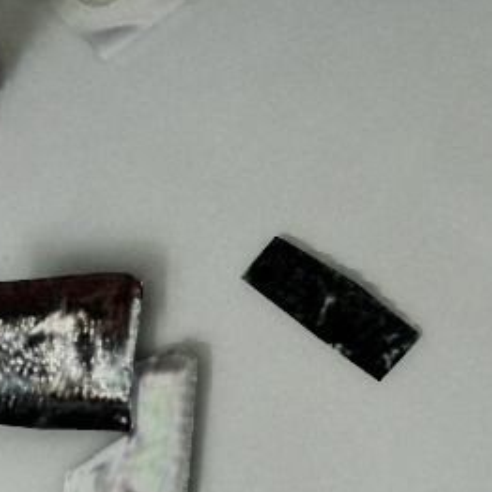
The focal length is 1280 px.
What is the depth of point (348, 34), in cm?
86.1
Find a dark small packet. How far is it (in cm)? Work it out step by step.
Location: (59, 352)
Endpoints: (40, 429), (53, 276)
Apparent size = √((53 - 40)² + (429 - 276)²) = 154 px
Real size ≈ 9.0 cm
Depth = focal length × real size / apparent size = 1280 × 9.0 / 154 = 74.8 cm
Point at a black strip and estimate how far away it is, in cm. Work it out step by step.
Location: (320, 305)
Endpoints: (261, 253), (401, 358)
Apparent size = √((401 - 261)² + (358 - 253)²) = 175 px
Real size ≈ 10.8 cm
Depth = focal length × real size / apparent size = 1280 × 10.8 / 175 = 79.0 cm
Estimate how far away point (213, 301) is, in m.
0.78
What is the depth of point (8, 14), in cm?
87.0
